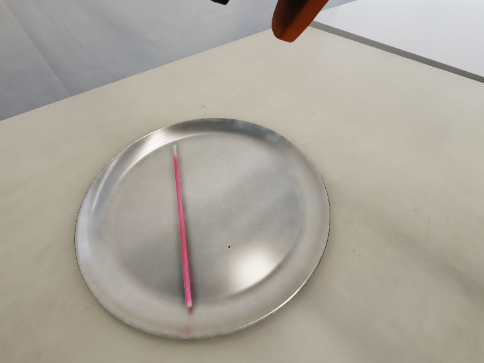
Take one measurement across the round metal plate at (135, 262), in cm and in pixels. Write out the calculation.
Actual size ~ 25.3 cm
Edge pixels: (87, 286), (317, 170)
Apparent size = sqrt((317 - 87)**2 + (286 - 170)**2) = 258 px
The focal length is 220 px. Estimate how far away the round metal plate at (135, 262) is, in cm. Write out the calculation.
Depth = focal length * actual size / apparent size = 220 * 25.3 / 258 = 21.6 cm
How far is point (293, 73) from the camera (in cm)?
43.6
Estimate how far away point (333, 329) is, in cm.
17.4
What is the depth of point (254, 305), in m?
0.177
